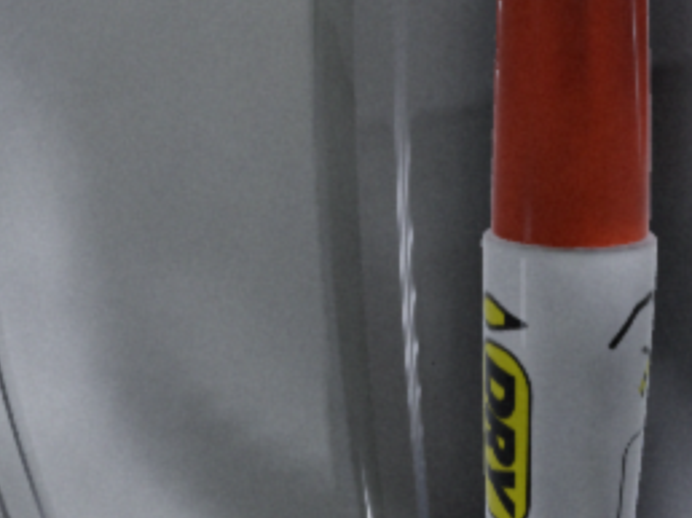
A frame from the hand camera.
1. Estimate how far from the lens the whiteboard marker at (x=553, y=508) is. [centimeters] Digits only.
6.4
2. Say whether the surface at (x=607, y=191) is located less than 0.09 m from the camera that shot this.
yes
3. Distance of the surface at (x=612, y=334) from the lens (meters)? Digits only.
0.059
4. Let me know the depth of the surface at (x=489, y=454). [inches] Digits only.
2.8
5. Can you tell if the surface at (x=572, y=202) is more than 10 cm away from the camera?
no
